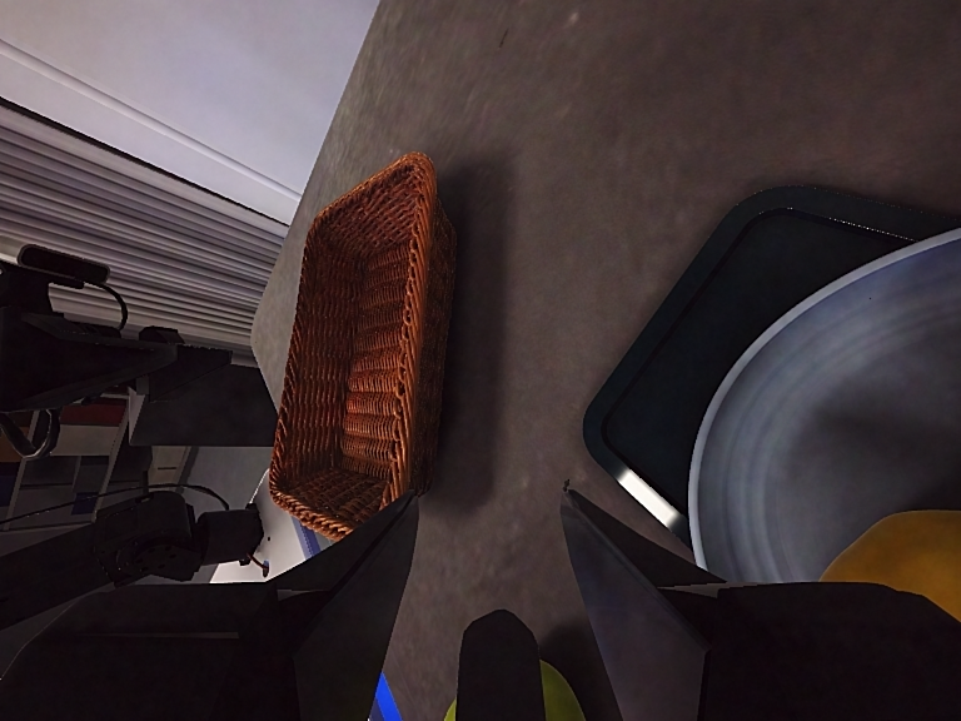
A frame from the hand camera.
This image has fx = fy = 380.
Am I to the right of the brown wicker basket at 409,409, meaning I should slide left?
yes
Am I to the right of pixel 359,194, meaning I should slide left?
yes
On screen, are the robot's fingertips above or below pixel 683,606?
above
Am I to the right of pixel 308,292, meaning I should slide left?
yes
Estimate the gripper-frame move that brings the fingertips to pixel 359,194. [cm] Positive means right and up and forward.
[-11.2, 15.1, 24.8]
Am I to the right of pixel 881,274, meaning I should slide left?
no
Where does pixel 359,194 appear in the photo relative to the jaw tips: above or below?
above
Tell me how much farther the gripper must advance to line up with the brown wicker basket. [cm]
11.9
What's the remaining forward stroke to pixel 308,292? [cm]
28.1
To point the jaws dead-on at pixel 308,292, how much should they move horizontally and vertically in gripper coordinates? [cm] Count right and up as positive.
[-18.0, 6.5]
